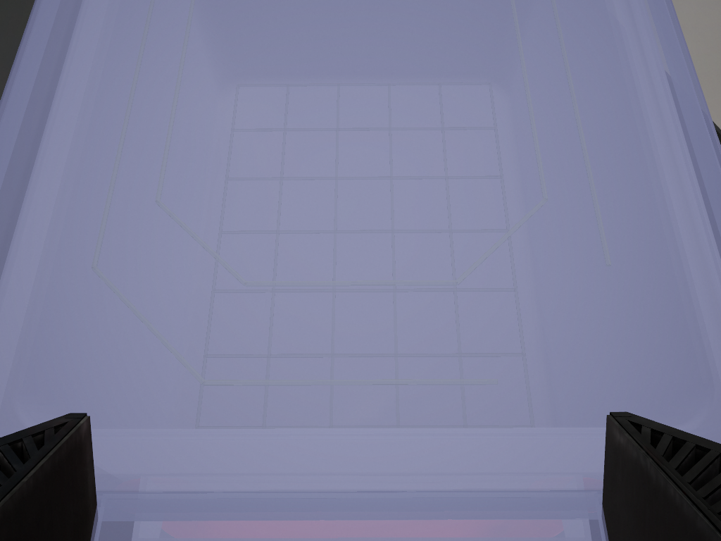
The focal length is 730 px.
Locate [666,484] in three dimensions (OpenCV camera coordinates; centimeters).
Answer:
(3.5, 2.5, 8.4)

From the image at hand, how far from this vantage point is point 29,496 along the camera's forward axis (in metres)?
0.086

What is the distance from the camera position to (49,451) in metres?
0.093

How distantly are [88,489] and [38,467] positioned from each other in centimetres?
1.7

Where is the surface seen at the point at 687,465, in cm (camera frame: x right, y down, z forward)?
(4.1, 2.5, 9.1)

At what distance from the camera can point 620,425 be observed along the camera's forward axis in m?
0.100

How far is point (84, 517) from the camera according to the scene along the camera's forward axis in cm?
10.2

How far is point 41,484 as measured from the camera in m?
0.089

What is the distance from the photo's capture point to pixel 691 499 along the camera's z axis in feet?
0.261

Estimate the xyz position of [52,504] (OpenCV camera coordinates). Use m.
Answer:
(-0.039, 0.030, 0.092)

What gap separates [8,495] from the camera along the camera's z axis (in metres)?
0.081

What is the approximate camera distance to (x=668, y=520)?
0.084 m

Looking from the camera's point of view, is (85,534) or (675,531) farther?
(85,534)

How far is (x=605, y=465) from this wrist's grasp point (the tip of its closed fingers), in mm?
39

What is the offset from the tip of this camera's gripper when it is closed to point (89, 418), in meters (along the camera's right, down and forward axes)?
(-0.037, -0.011, -0.013)

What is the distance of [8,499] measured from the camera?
0.264 ft

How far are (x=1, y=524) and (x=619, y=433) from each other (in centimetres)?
7.7

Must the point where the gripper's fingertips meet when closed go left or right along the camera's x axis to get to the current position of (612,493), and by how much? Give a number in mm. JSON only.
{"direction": "right", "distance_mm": 37}
